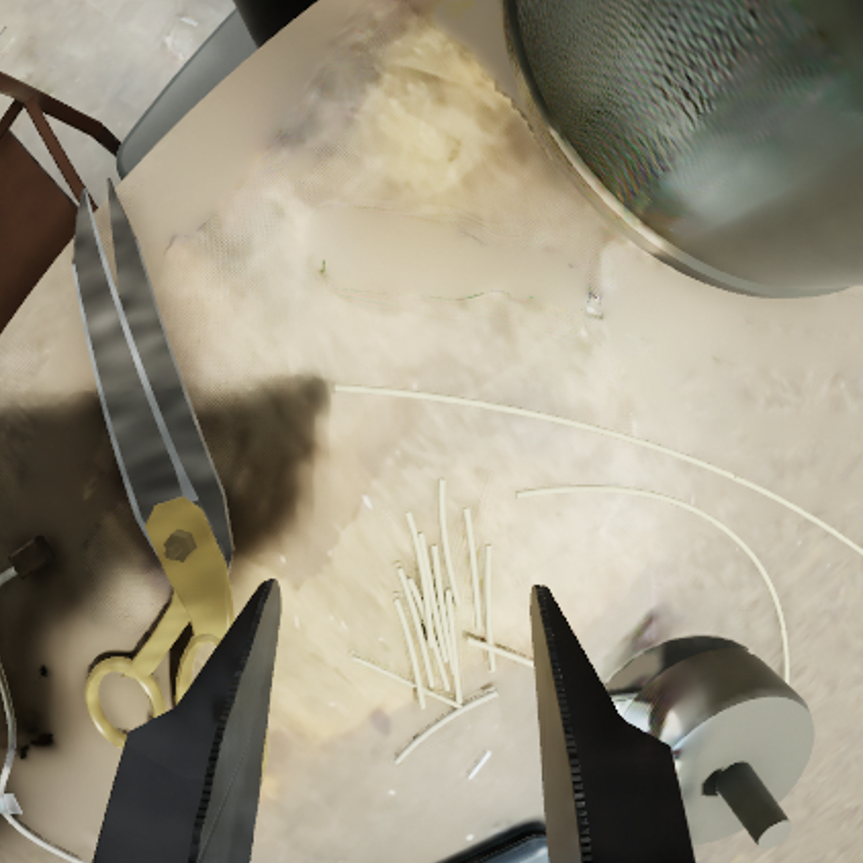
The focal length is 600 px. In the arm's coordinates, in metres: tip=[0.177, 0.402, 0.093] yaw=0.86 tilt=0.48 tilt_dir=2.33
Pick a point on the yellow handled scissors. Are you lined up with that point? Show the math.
Yellow handled scissors: pixel (144, 448)
Spot straight below the gripper: (403, 458)
Offset right in the picture: about -0.090 m
Offset up in the picture: about 0.006 m
Picture right, in the arm's axes = (cos(yaw), sin(yaw)) = (cos(0.86), sin(0.86)) = (0.652, 0.758)
Picture up, in the arm's axes = (-sin(yaw), cos(yaw)) = (-0.758, 0.652)
Move = offset right * picture right + offset up * picture up = -0.090 * (0.652, 0.758) + 0.006 * (-0.758, 0.652) = (-0.063, -0.064) m
Goal = tip + move = (0.177, 0.402) + (-0.063, -0.064) = (0.114, 0.338) m
Length of the move = sqrt((-0.063)^2 + (-0.064)^2) = 0.090 m
Lined up (within 0.02 m)? 0.090 >= 0.02, so no
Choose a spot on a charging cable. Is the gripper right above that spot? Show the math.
Charging cable: pixel (21, 565)
Spot straight below the gripper: (403, 458)
Offset right in the picture: about -0.154 m
Offset up in the picture: about -0.042 m
Picture right, in the arm's axes = (cos(yaw), sin(yaw)) = (cos(0.86), sin(0.86)) = (0.652, 0.758)
Picture up, in the arm's axes = (-sin(yaw), cos(yaw)) = (-0.758, 0.652)
Move = offset right * picture right + offset up * picture up = -0.154 * (0.652, 0.758) + (-0.042) * (-0.758, 0.652) = (-0.069, -0.144) m
Goal = tip + move = (0.177, 0.402) + (-0.069, -0.144) = (0.108, 0.258) m
Length of the move = sqrt((-0.069)^2 + (-0.144)^2) = 0.160 m
Lined up (within 0.02 m)? 0.160 >= 0.02, so no
